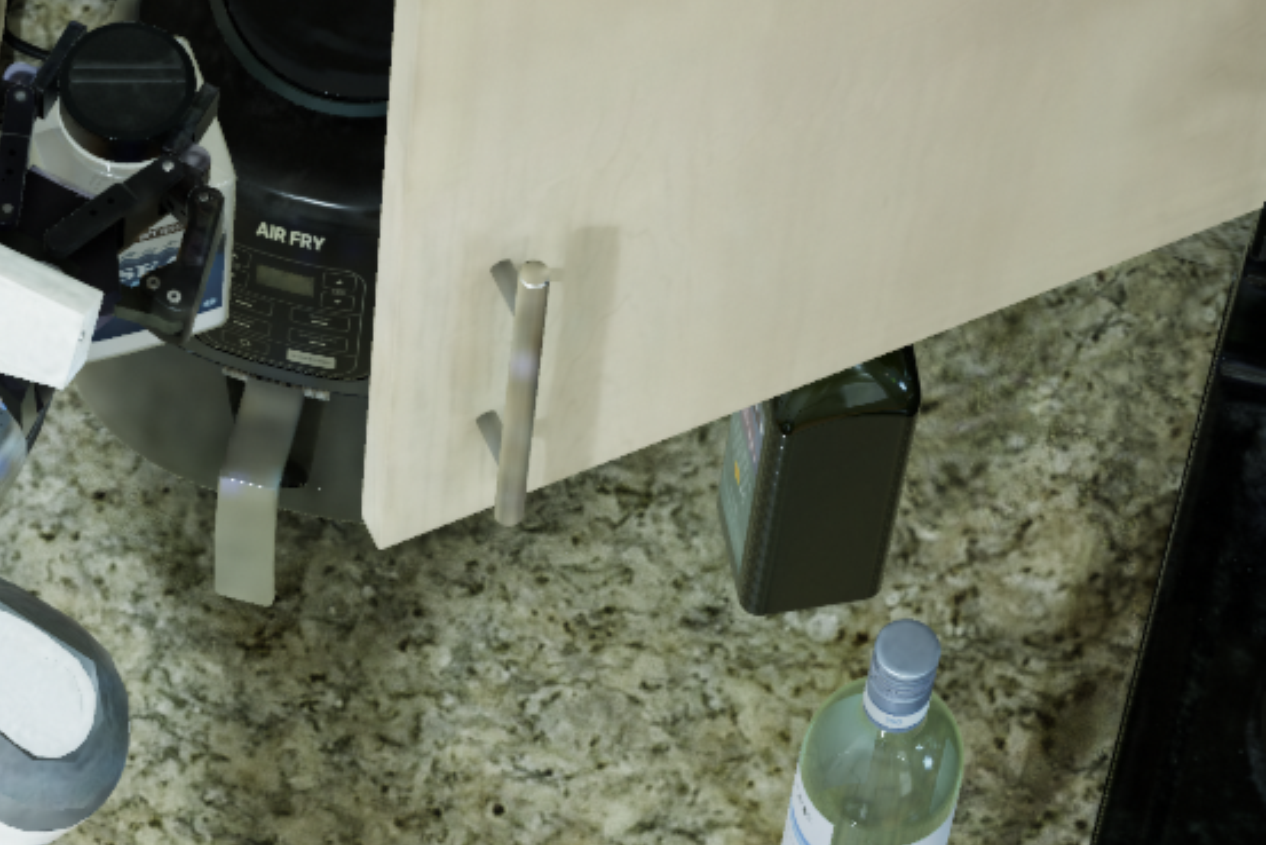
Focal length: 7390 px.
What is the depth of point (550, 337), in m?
2.90
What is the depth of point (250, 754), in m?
3.61
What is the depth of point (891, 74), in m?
2.82
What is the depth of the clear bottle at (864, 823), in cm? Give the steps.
Actual size ≈ 7.4 cm
Edge pixels: (789, 805), (945, 844)
Apparent size = √((945 - 789)² + (844 - 805)²) = 161 px
Depth = focal length · actual size / apparent size = 7390 · 7.4 / 161 = 339.7 cm
